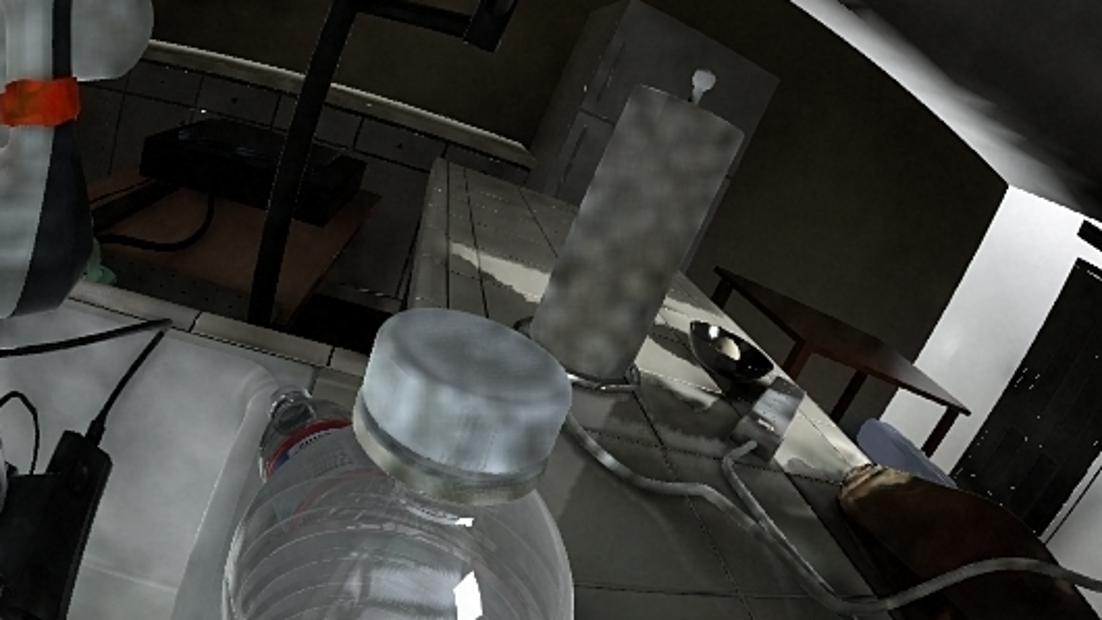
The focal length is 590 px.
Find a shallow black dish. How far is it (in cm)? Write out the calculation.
Location: (732, 369)
Endpoints: (688, 335), (765, 374)
Size in pixels = sqrt((765 - 688)^2 + (374 - 335)^2) = 86 px
Physical size: about 11.9 cm
Depth = focal length * physical size / size in pixels = 590 * 11.9 / 86 = 81.6 cm
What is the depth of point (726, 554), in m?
0.422
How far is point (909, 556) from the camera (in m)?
0.463
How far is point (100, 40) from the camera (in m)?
0.316
